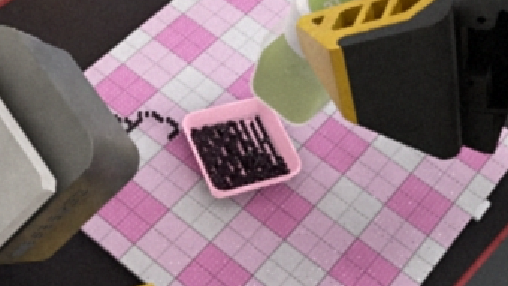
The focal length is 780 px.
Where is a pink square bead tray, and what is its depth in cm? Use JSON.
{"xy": [250, 110], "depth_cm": 42.3}
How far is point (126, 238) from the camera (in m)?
0.383
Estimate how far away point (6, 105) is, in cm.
17.2
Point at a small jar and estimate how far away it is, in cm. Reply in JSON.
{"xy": [275, 57], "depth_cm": 30.7}
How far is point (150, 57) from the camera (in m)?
0.443
